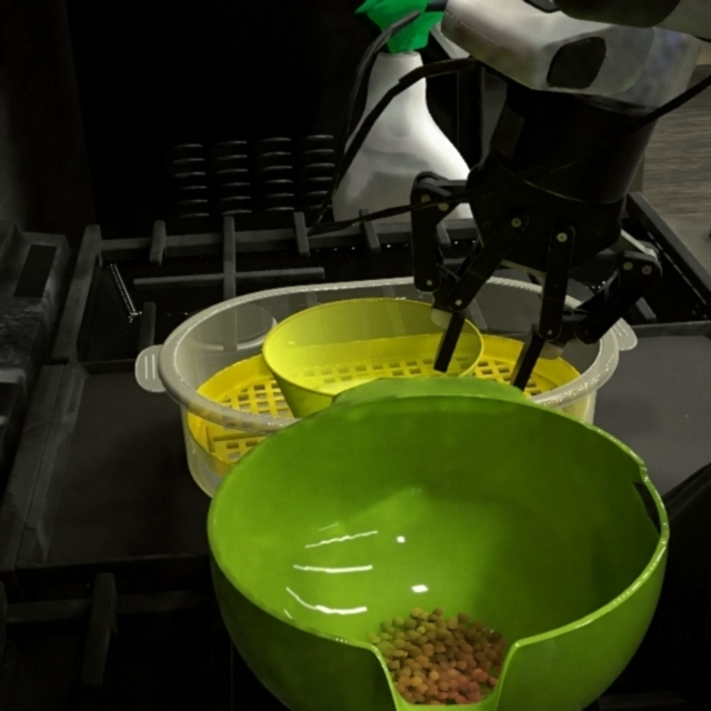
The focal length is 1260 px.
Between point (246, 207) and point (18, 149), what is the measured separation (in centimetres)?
24.2

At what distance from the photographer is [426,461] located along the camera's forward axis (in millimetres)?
605

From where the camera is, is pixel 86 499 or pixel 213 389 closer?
pixel 86 499

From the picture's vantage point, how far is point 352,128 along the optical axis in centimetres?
117.1

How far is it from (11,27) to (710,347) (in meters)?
0.780

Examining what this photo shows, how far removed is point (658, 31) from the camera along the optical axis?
0.571 meters

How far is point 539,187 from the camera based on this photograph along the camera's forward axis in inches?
24.37

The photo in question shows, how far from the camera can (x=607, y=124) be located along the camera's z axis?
599mm

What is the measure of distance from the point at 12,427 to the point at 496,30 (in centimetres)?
40.7

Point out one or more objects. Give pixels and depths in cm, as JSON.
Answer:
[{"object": "green colander bowl", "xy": [309, 572], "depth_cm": 58.0}, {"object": "grate", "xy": [211, 242], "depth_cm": 105.7}, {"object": "lentils", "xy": [429, 678], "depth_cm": 53.7}]

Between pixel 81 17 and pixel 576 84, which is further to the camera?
pixel 81 17

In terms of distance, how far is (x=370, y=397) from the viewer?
0.604 meters

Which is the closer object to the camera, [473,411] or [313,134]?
[473,411]

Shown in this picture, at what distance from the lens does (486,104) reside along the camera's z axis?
1.706 metres

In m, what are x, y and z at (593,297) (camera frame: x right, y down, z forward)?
(0.130, -0.032, 0.689)

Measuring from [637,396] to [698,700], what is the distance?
0.942 ft

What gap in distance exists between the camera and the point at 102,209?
1.185 m

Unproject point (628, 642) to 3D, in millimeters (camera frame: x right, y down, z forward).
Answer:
(100, 105, 463)
